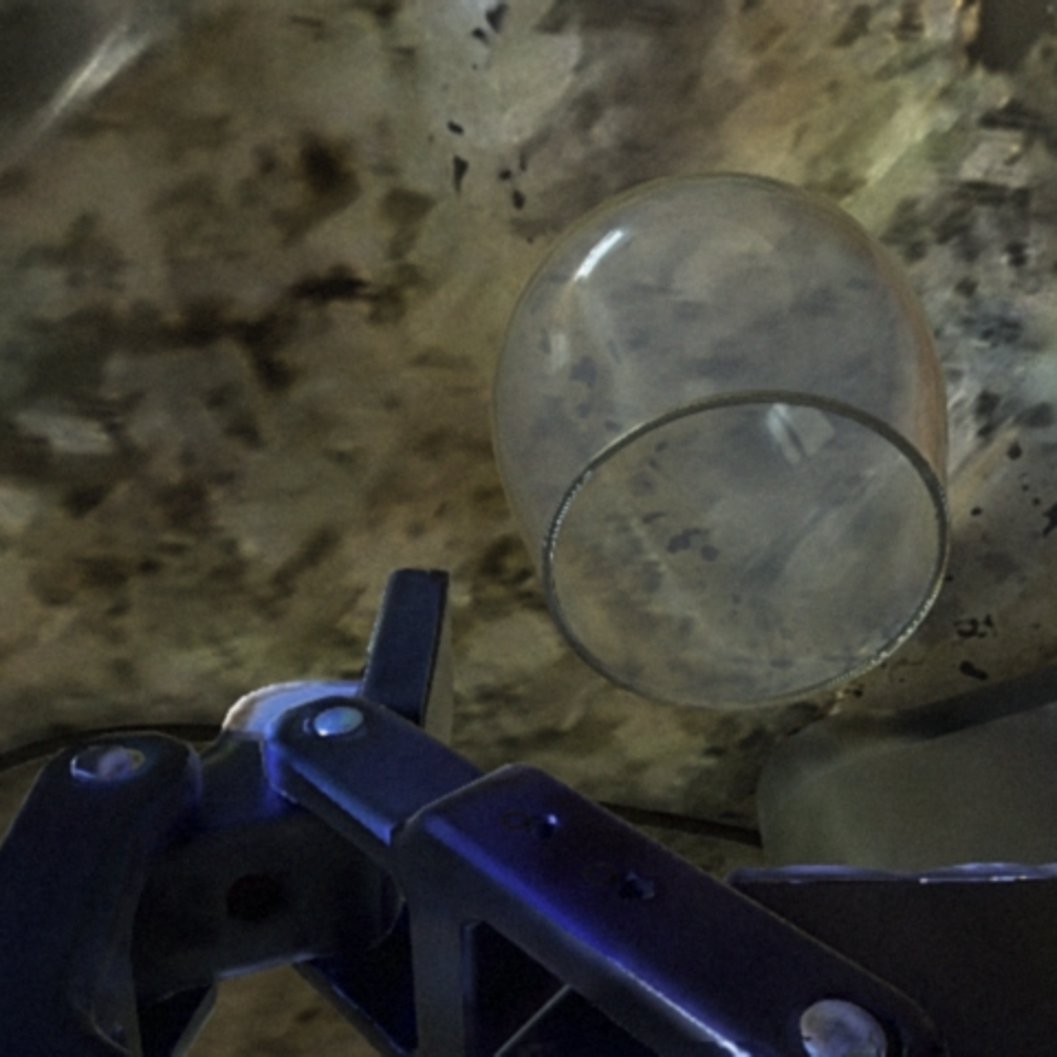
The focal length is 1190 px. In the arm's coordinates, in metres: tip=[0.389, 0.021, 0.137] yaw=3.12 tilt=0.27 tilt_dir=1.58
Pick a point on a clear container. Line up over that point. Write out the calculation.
Clear container: at (712, 534)
Spot straight below the gripper: (694, 277)
Offset right in the picture ≈ 0.005 m
Offset up in the picture ≈ -0.051 m
Picture right, in the arm's axes = (cos(yaw), sin(yaw)) = (cos(3.12), sin(3.12)) = (-1.000, 0.022)
Picture up, in the arm's axes = (-sin(yaw), cos(yaw)) = (-0.022, -1.000)
Move = offset right · picture right + offset up · picture up = 0.005 · (-1.000, 0.022) + (-0.051) · (-0.022, -1.000) = (-0.004, 0.051) m
New position = tip + move = (0.389, 0.021) + (-0.004, 0.051) = (0.385, 0.072) m
Length of the move = √((-0.004)² + 0.051²) = 0.051 m
Lined up before the move (within 0.02 m)? 0.051 ≥ 0.02, so no
